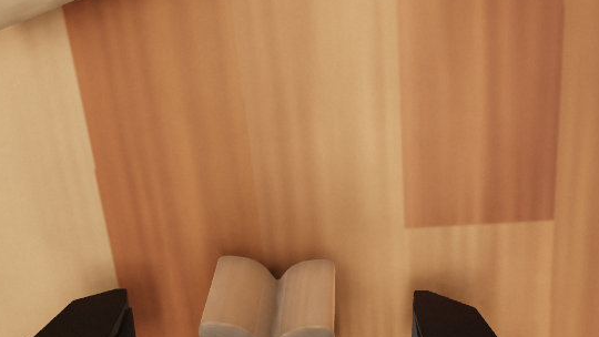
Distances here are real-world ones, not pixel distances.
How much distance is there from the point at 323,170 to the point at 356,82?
1.9cm

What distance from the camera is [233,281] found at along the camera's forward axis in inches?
6.08

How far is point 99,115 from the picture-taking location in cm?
15.4

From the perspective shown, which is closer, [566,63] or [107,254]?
[566,63]

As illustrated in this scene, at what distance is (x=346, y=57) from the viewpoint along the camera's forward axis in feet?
0.48

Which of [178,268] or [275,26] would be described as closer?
[275,26]

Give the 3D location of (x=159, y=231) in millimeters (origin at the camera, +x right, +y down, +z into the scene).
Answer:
(-28, 13, 163)

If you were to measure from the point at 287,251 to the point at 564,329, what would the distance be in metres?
0.06

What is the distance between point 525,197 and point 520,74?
0.083 ft

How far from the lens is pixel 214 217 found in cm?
16.1

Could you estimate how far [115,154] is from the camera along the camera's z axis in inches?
6.17

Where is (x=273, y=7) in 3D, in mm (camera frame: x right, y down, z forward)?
(-5, -29, 144)

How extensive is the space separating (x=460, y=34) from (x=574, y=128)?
29mm

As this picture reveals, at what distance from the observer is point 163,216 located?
0.16 m

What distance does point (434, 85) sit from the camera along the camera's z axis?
14.8cm

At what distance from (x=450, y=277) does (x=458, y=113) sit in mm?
36

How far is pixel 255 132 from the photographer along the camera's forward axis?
15.3 cm

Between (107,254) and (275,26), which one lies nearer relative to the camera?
(275,26)

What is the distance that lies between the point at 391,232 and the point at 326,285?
0.70 inches

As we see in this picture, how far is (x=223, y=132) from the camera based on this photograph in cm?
15.4

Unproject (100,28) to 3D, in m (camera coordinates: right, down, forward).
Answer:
(-0.036, -0.025, 0.147)
